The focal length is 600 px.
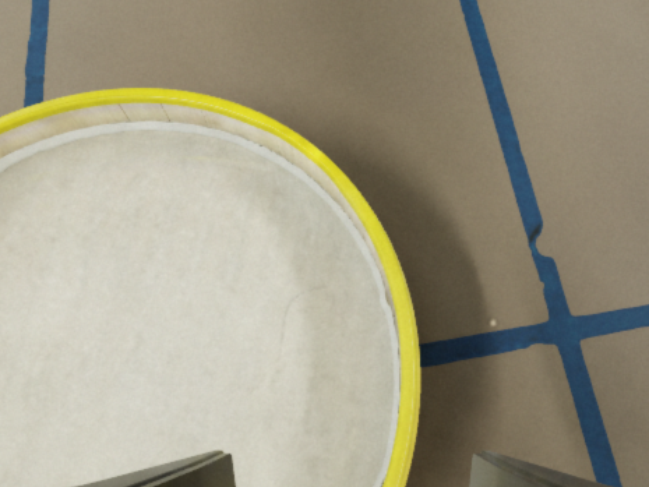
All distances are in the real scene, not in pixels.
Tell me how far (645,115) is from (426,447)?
0.199 meters

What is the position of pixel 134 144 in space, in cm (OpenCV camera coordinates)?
(-8.3, -4.4, 26.9)

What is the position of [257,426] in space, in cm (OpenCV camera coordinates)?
(-2.5, 6.8, 23.4)

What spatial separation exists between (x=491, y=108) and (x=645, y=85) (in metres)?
0.084

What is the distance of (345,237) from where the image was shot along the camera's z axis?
0.249 m

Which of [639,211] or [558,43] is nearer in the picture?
[639,211]

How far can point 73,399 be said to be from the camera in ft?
0.795

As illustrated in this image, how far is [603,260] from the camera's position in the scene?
27.4 centimetres

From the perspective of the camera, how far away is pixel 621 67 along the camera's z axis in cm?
30.6

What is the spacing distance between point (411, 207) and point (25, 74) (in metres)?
0.216

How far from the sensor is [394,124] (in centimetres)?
30.3

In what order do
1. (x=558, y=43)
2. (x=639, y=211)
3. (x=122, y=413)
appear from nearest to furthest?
(x=122, y=413) < (x=639, y=211) < (x=558, y=43)

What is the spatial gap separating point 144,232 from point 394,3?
0.610ft

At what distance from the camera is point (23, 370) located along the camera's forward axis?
9.73 inches

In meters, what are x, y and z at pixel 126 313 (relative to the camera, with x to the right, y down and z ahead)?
(-0.079, 0.027, 0.251)

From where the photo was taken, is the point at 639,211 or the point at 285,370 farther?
the point at 639,211

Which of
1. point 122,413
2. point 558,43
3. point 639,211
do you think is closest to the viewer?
point 122,413

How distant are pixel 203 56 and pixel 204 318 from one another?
15.2 centimetres

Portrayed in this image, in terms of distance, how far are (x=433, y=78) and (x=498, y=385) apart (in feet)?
0.518

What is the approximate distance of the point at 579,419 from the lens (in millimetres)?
253

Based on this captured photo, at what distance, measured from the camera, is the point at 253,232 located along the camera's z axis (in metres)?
0.260

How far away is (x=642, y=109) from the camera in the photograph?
0.298m

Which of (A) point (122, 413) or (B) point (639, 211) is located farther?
(B) point (639, 211)
